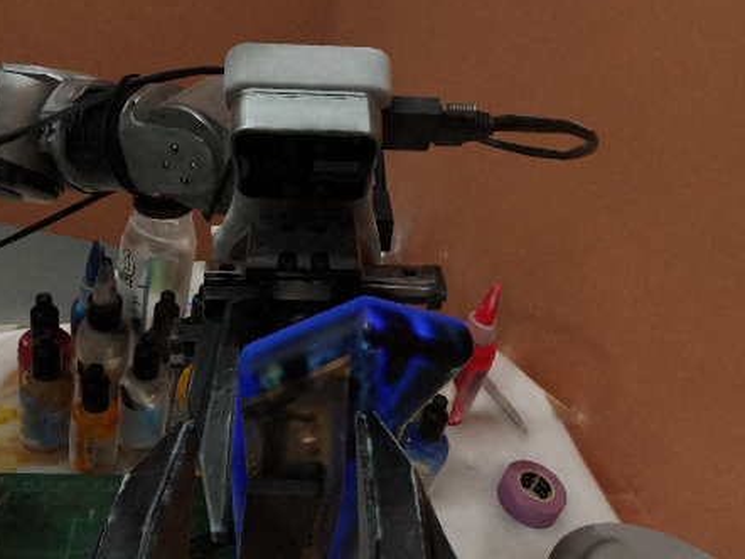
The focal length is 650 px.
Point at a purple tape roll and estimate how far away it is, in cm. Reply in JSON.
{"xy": [516, 504], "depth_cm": 44.0}
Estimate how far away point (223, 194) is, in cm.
31.1
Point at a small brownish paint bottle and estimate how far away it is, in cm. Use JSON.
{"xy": [41, 438], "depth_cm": 40.5}
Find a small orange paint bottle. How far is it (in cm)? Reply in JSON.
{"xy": [90, 440], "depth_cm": 39.3}
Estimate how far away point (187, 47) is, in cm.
159.6
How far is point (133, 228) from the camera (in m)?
0.438
